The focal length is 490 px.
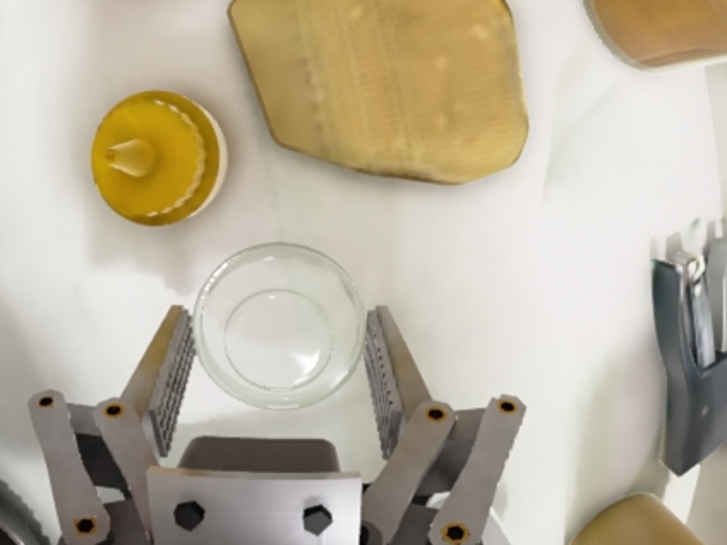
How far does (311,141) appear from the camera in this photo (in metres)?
0.191

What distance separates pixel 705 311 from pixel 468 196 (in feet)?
0.500

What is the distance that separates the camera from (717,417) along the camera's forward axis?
0.787ft

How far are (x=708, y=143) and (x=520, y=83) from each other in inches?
5.21

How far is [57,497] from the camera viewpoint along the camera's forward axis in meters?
0.085

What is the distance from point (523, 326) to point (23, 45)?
0.891 feet

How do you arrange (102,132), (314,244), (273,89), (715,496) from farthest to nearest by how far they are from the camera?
1. (715,496)
2. (314,244)
3. (273,89)
4. (102,132)

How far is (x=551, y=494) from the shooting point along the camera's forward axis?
25.8cm

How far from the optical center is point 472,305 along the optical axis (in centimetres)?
22.3

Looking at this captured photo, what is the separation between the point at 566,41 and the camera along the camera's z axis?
20.3cm

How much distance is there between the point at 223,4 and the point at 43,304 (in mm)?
161

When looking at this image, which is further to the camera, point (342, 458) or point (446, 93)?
point (342, 458)

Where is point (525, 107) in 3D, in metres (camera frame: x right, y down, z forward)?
(0.073, -0.070, 0.200)

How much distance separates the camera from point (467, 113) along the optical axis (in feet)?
0.646

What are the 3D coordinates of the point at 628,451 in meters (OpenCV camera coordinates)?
(0.163, 0.113, 0.261)

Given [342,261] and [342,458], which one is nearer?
[342,261]

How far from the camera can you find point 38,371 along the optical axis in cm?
20.3
